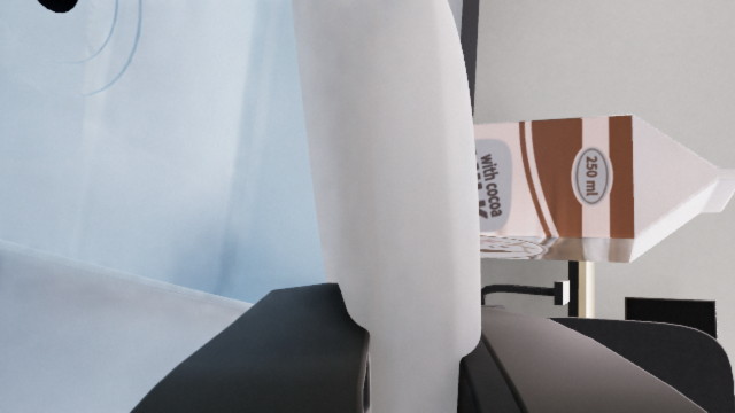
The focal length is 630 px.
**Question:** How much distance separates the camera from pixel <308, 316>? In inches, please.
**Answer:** Estimated at 2.5in.

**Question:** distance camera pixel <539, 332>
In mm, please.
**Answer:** About 66mm.

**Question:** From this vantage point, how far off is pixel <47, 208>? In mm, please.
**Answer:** Approximately 154mm.

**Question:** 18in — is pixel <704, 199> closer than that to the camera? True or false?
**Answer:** True.

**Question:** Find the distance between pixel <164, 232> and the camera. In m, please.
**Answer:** Pixel <164, 232> sits about 0.193m away.

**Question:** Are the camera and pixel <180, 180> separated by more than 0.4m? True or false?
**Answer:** False.

